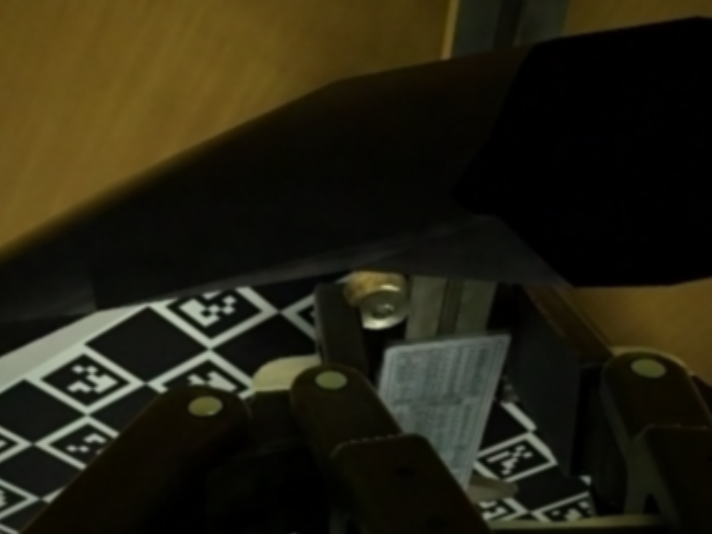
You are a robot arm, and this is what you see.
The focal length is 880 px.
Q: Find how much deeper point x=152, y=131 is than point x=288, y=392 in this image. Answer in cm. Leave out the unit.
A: 2.6
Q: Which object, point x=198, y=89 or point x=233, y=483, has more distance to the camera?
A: point x=198, y=89
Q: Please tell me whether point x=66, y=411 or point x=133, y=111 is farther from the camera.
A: point x=66, y=411
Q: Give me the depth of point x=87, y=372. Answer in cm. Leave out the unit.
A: 20.1
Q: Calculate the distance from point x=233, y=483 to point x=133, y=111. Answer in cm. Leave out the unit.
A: 7.3
